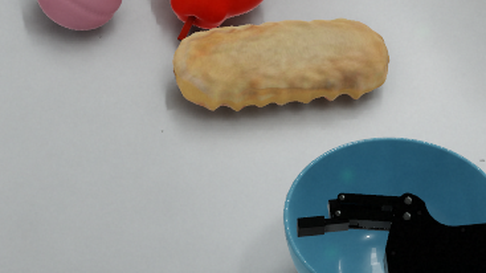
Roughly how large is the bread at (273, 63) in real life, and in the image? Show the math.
True span ≈ 15.2 cm
Edge pixels: (174, 74), (387, 52)
Span in the image = sqrt((387 - 174)^2 + (74 - 52)^2) = 214 px
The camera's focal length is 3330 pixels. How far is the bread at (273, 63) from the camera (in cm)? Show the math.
Distance = focal length * true span / span in the image = 3330 * 15.2 / 214 = 236.5 cm
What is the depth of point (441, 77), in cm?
238.6
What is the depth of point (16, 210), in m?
2.268
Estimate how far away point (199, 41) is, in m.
2.352
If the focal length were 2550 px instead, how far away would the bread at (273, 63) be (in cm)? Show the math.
Distance = focal length * true span / span in the image = 2550 * 15.2 / 214 = 181.1 cm
